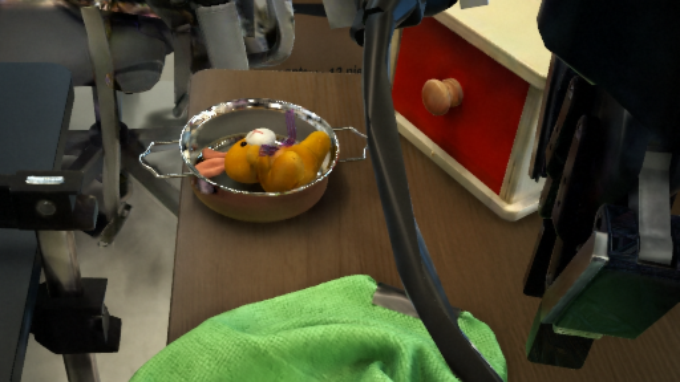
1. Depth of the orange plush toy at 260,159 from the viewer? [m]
Around 0.508 meters
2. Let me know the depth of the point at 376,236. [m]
Around 0.519 meters
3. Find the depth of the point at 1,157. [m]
Around 0.492 meters
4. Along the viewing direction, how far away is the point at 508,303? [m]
Around 0.486 meters
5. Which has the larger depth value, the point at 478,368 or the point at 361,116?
The point at 361,116
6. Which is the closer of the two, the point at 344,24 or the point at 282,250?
The point at 344,24
